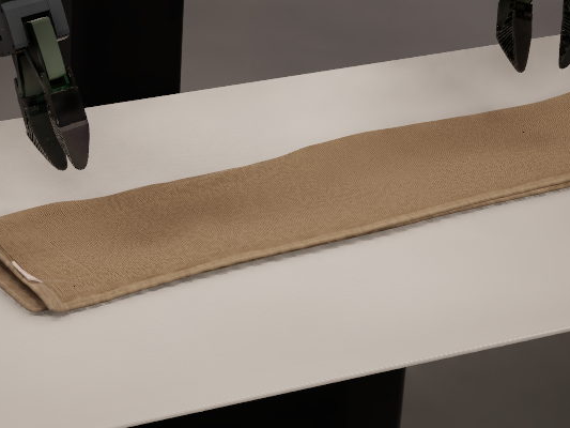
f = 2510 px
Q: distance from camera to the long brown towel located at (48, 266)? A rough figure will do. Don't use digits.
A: Seven feet.
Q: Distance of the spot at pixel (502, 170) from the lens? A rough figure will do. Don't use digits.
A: Eight feet.
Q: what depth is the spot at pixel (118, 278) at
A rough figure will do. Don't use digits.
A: Seven feet.
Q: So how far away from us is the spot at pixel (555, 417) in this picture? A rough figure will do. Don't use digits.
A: Twelve feet.
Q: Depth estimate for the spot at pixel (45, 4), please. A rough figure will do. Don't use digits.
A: Eight feet.
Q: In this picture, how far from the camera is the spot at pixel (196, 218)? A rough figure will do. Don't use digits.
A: Eight feet.
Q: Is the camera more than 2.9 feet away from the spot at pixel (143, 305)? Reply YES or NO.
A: YES.
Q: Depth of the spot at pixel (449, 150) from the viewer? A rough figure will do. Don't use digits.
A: Eight feet.
